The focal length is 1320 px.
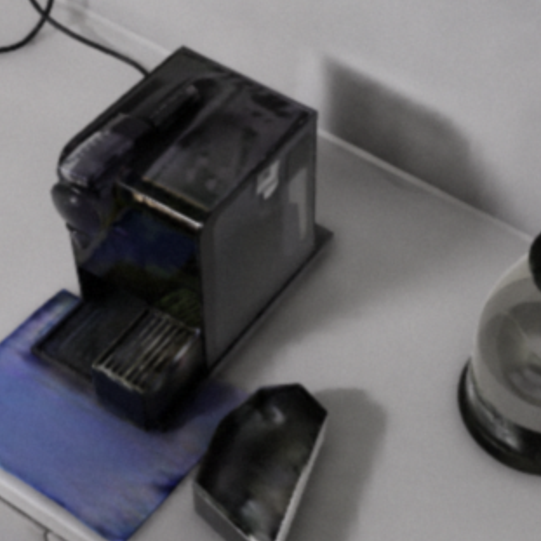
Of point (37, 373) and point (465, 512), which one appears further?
point (37, 373)

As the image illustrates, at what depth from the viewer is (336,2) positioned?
4.745ft

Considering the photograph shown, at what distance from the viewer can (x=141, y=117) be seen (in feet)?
4.185

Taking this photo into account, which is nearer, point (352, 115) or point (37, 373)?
point (37, 373)

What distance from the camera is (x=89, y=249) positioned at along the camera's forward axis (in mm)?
1332

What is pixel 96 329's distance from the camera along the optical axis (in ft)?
4.611

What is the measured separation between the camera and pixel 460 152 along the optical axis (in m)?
1.484

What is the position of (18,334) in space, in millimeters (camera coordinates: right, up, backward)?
(-262, -67, -1402)

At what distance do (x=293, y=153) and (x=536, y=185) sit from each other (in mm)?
315

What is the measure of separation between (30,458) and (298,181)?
378 mm

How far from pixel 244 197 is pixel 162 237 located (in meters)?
0.084

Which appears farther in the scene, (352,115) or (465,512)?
(352,115)

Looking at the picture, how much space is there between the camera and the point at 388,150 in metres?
1.556

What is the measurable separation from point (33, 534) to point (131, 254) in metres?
0.306

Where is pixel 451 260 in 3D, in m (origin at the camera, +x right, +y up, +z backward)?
(0.205, 0.012, -1.487)

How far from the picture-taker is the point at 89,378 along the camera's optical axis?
136.6cm

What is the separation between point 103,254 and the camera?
1.323 meters
